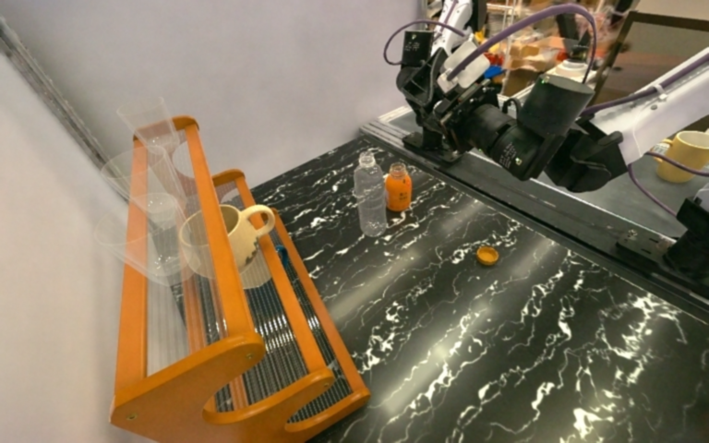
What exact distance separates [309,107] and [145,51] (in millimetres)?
434

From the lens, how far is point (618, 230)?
0.652m

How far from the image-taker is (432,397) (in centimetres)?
45.9

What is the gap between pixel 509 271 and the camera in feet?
1.989

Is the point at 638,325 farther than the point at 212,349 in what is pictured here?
Yes

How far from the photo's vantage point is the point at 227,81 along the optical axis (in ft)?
2.503

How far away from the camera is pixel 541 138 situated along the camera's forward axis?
0.352 metres

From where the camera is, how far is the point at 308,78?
89.4 cm

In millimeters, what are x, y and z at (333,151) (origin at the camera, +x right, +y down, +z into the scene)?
(-70, -235, 1005)

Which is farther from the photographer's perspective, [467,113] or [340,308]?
[340,308]

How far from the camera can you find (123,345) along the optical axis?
0.814 ft

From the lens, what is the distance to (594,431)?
0.411 metres

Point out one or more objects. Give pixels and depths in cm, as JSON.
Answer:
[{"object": "clear glass", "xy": [153, 237], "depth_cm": 24.2}, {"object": "orange bottle", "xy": [397, 187], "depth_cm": 71.0}, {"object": "clear bottle", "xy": [371, 187], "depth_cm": 60.3}]

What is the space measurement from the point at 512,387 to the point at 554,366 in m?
0.079

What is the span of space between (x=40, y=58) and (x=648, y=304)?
3.913ft

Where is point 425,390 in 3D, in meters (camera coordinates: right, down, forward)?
(0.110, 0.265, 0.466)

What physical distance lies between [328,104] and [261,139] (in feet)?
0.823

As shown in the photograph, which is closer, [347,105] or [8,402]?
[8,402]
